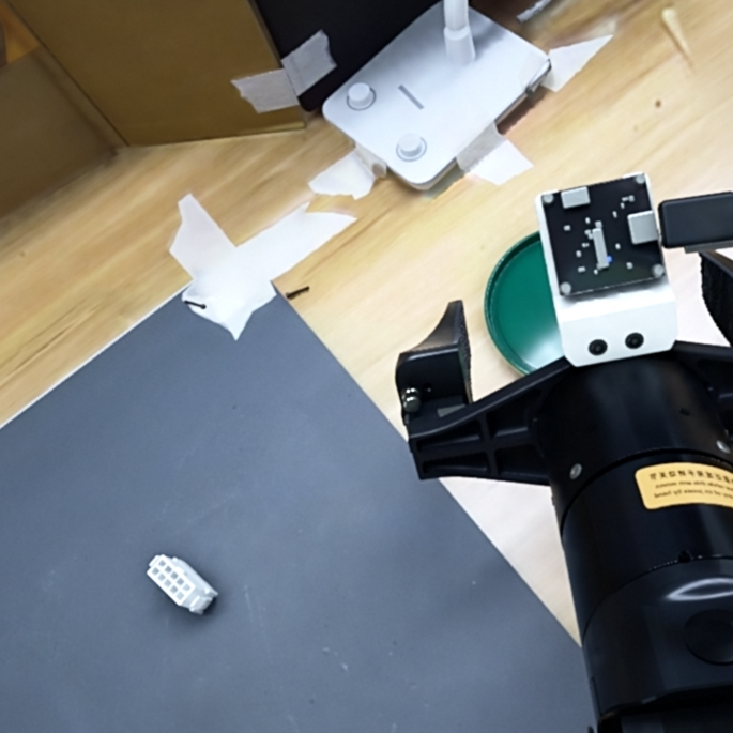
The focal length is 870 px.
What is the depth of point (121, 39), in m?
0.44
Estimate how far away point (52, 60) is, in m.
0.45
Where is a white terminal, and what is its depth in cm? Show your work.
Location: (174, 584)
Opposite edges: (155, 558), (206, 606)
Apparent span = √((206 - 155)² + (606 - 558)²) = 70 px
Real span ≈ 3.2 cm
Depth = focal length × real span / apparent span = 870 × 3.2 / 70 = 39.8 cm
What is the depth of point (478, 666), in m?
0.37
